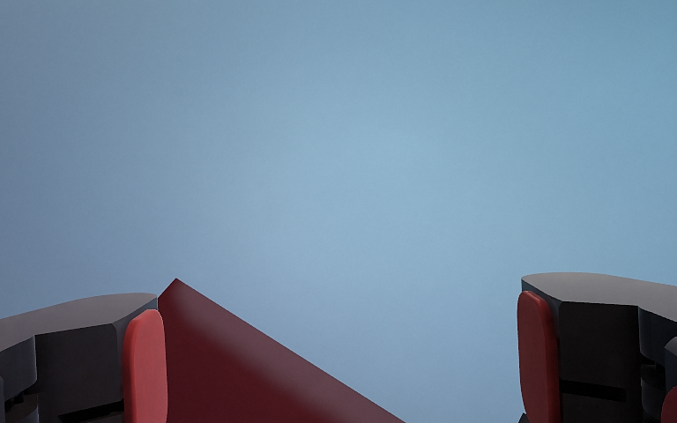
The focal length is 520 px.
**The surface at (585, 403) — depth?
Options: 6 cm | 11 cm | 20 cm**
11 cm

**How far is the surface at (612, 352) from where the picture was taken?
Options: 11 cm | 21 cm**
11 cm

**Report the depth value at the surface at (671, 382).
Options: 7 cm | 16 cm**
7 cm

